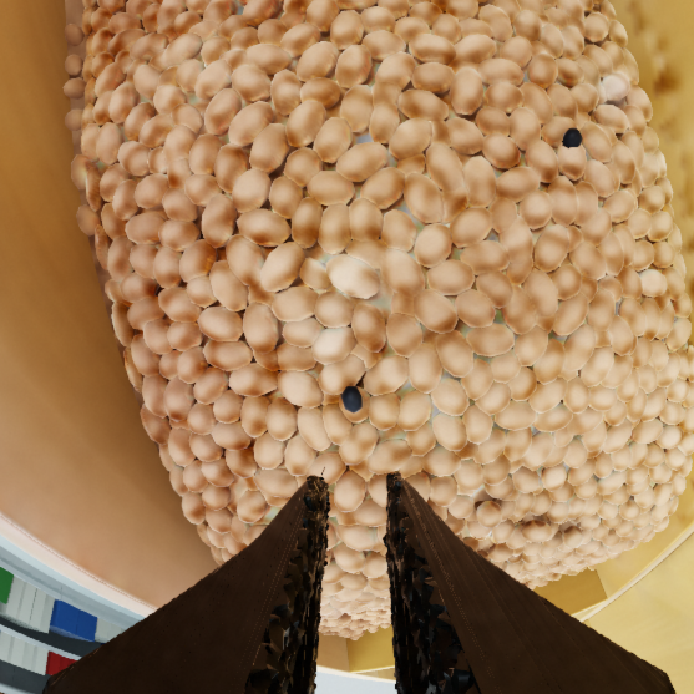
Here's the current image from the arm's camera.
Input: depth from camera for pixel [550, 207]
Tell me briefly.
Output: 11.5 cm or so.
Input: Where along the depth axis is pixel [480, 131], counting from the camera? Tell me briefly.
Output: Depth: 11.6 cm.
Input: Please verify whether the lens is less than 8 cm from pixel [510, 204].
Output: No.
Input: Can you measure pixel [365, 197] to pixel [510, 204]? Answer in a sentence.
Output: I'd say 4.6 cm.
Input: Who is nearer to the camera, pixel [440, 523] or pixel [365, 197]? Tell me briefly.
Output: Pixel [440, 523], it seems.
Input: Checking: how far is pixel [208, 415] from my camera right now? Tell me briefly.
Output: Approximately 13.5 cm.
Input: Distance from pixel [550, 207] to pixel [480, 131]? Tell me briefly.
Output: About 3.4 cm apart.
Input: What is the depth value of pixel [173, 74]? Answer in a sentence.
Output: The depth is 11.3 cm.
